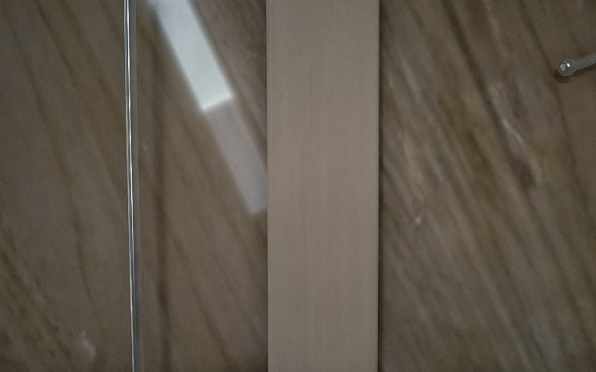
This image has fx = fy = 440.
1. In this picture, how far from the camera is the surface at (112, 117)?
5.0 in
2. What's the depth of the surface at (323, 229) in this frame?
4.4 in
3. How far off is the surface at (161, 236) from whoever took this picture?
5.0 in
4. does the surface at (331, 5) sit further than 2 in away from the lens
Yep
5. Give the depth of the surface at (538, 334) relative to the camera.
4.9 in
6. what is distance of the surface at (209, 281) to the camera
5.0 in
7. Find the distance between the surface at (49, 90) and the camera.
5.0 in
